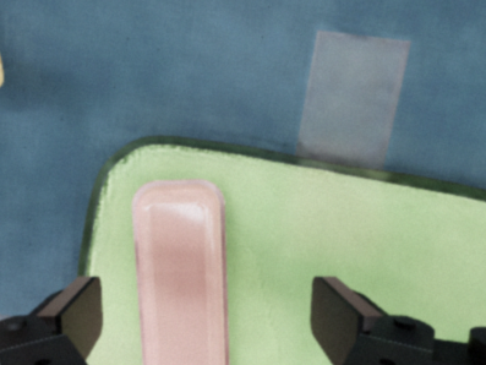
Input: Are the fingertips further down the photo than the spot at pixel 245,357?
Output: No.
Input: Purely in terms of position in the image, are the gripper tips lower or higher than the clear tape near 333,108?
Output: Lower.
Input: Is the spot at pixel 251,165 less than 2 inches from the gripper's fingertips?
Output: No.
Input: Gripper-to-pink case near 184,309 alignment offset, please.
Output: Left: 0.4 inches, down: 1.1 inches.
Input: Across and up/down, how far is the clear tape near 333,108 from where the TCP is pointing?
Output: Right: 2.9 inches, up: 3.1 inches.
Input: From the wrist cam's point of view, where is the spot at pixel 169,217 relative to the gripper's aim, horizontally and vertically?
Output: Left: 0.7 inches, up: 0.9 inches.
